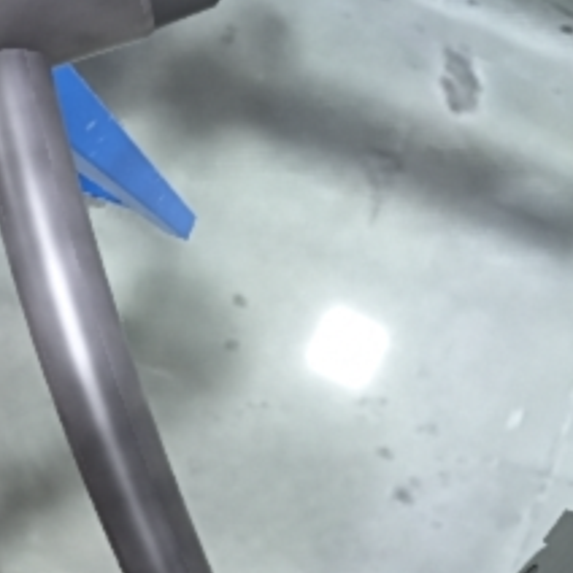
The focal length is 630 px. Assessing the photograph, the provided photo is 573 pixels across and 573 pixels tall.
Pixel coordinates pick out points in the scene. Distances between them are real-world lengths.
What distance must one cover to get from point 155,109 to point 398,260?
1.485 ft

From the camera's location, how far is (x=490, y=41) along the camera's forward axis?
977mm

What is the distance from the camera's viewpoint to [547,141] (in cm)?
97.1

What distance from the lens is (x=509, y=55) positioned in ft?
3.21

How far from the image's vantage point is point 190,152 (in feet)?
3.15

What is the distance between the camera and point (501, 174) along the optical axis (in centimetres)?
96.7

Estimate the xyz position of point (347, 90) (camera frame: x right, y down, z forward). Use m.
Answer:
(0.093, -0.315, 0.969)

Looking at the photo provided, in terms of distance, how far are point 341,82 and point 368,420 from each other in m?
0.54

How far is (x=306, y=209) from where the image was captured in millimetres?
960

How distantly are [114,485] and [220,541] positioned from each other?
0.96m

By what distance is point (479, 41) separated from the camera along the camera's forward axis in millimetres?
977

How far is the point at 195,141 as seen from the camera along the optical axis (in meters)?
0.96

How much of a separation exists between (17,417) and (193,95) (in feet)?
1.91

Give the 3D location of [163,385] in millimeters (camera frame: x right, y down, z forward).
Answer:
(-190, 149, 945)

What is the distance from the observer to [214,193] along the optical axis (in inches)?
37.73

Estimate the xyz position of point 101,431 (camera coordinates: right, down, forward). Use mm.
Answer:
(-20, 15, 63)
